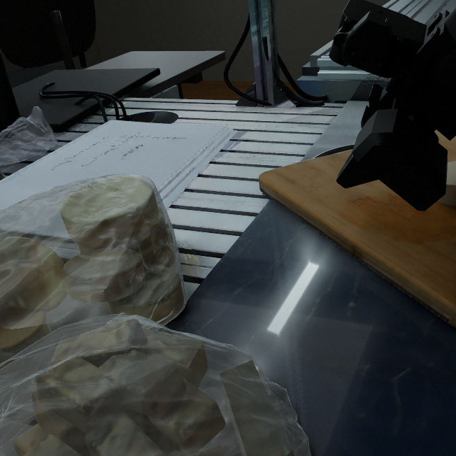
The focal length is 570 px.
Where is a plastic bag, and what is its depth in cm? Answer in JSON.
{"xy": [21, 147], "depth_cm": 71.3}
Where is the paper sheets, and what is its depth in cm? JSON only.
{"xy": [198, 168], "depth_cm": 66.9}
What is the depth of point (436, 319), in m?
0.389
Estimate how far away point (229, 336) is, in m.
0.390
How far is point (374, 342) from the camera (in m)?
0.373
